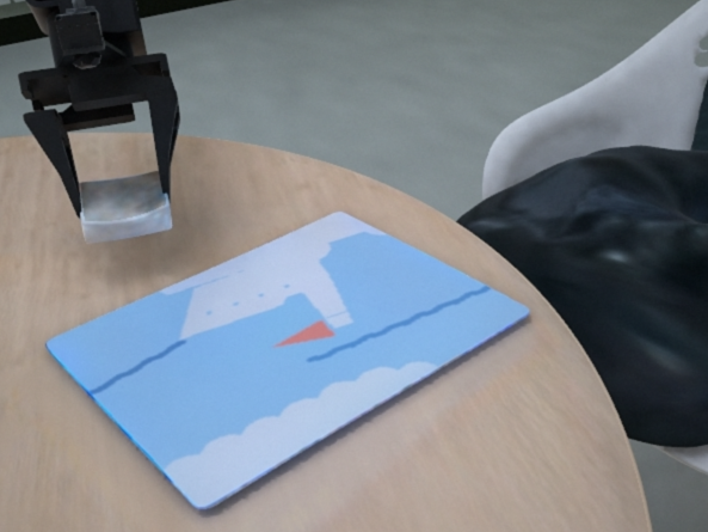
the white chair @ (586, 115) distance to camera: 119 centimetres
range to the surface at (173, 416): 51 centimetres
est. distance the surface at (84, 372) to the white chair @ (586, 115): 85 centimetres
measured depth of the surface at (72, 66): 61 centimetres
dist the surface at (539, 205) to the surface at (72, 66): 57 centimetres
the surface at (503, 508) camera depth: 45 centimetres
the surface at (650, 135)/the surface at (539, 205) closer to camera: the surface at (539, 205)
